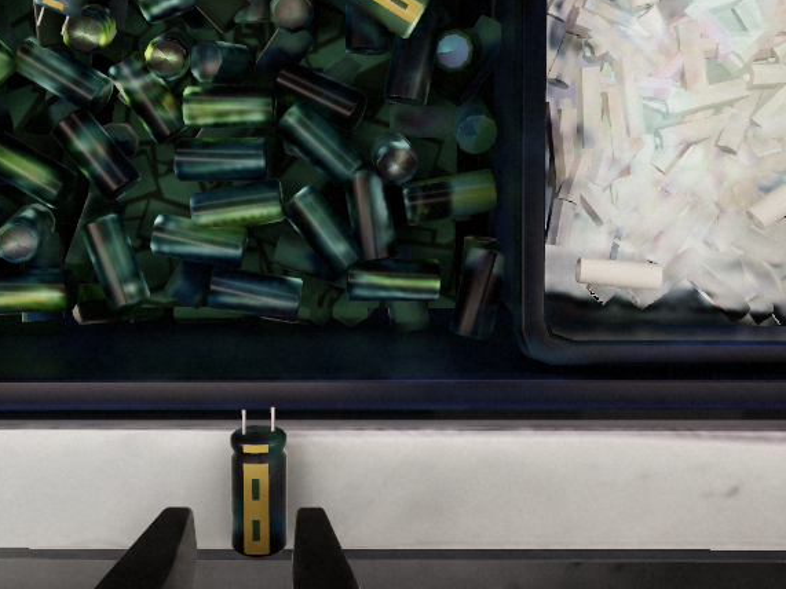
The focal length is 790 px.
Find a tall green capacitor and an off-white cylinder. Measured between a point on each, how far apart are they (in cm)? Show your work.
Tall green capacitor: at (255, 534), depth ~ 13.0 cm
Off-white cylinder: at (760, 209), depth ~ 14.4 cm
Difference in the image plane ~ 10.6 cm
Depth difference = 14.4 - 13.0 = 1.4 cm
Total distance = sqrt(difference in the image plane**2 + depth difference**2) = sqrt(10.6**2 + 1.4**2) = 10.7 cm
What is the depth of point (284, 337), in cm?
17.8
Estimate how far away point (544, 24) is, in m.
0.14
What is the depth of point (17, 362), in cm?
15.4
